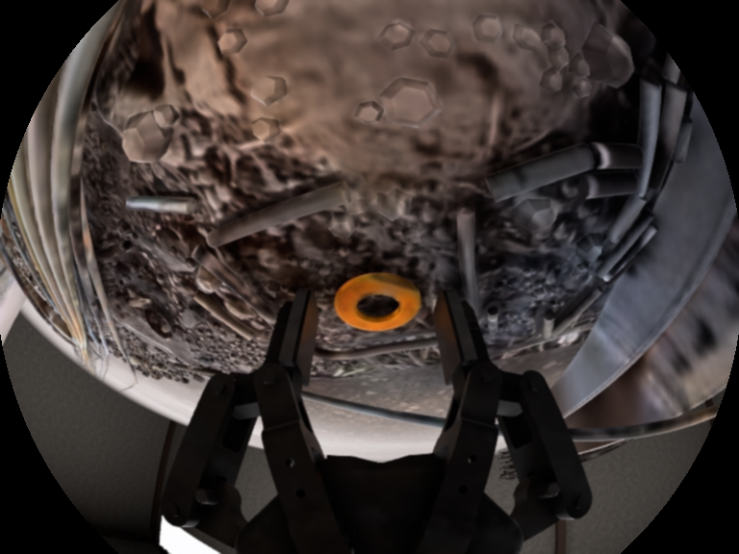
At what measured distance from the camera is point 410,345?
0.475 feet

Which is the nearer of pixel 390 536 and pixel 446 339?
pixel 390 536

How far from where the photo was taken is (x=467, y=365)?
8.5 cm

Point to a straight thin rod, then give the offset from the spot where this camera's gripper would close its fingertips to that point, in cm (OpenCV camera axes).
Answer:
[208,304], offset (-9.7, 0.2, 1.4)

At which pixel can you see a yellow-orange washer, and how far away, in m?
(398, 289), 0.109 m

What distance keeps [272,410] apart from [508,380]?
81 mm

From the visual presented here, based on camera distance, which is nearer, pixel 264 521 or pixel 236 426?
pixel 264 521

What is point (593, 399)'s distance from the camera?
0.496 ft

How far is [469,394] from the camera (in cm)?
7.2

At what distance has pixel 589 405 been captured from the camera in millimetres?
157

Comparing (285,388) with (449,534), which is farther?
(285,388)

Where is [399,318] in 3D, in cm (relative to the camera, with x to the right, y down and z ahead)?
(1.5, 2.1, 12.4)

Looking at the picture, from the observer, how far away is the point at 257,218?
0.078m

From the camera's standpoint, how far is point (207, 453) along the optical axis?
0.179 ft

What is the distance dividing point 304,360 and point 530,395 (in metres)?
0.084

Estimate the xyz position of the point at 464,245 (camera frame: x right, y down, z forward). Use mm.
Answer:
(33, -11, 84)

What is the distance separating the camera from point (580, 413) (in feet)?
0.567

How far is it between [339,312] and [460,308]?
55 millimetres

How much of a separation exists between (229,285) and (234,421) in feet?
0.185
